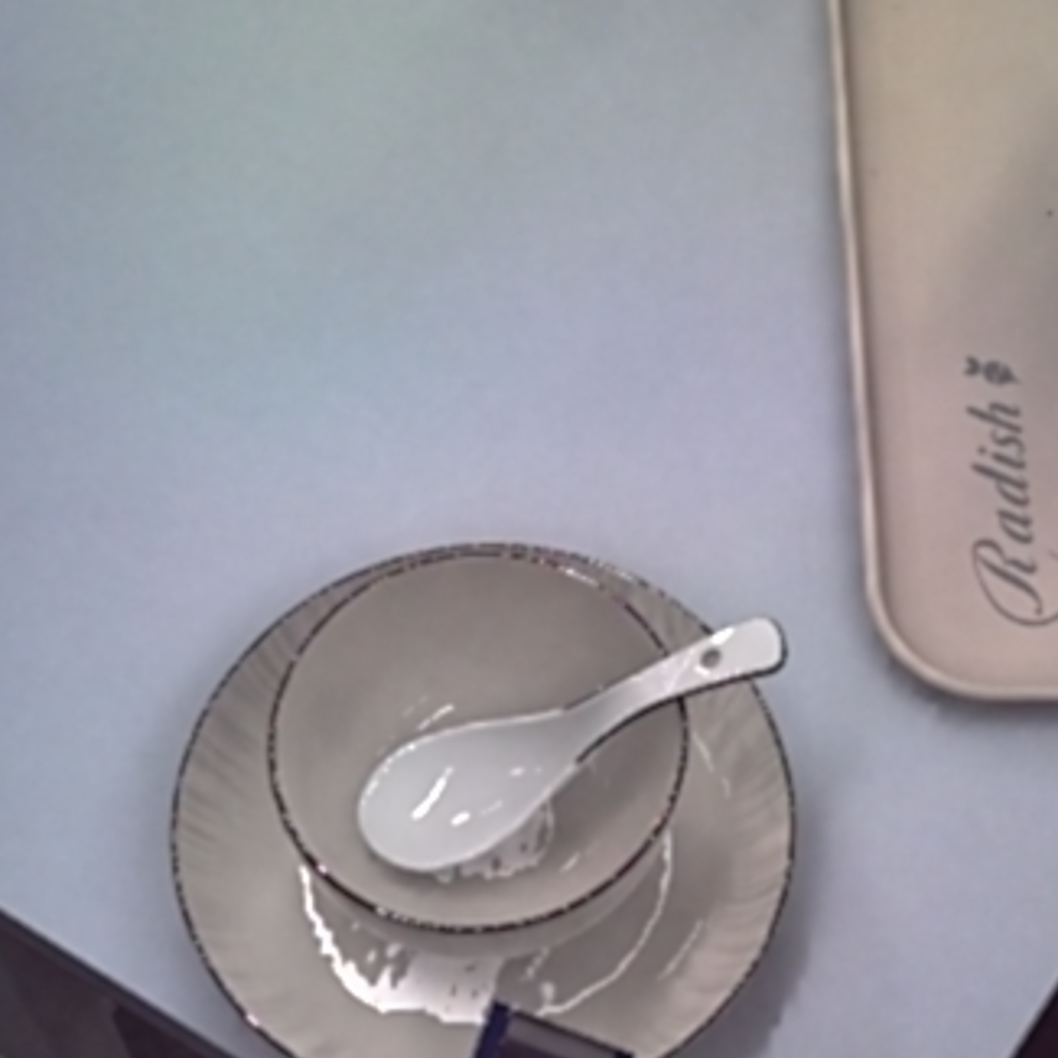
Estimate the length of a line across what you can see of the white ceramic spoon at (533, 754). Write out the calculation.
Actual size ≈ 13.6 cm
Endpoints: (365, 839), (780, 631)
Size in pixels = √((780 − 365)² + (839 − 631)²) = 464 px
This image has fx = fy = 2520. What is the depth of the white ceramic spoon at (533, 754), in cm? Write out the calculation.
Distance from the camera = focal length × actual size ÷ size in pixels = 2520 × 13.6 ÷ 464 = 73.9 cm
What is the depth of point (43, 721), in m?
0.77
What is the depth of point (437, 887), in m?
0.72
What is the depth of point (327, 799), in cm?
72.0
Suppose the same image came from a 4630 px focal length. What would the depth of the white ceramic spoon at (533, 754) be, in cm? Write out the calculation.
Distance from the camera = focal length × actual size ÷ size in pixels = 4630 × 13.6 ÷ 464 = 135.7 cm
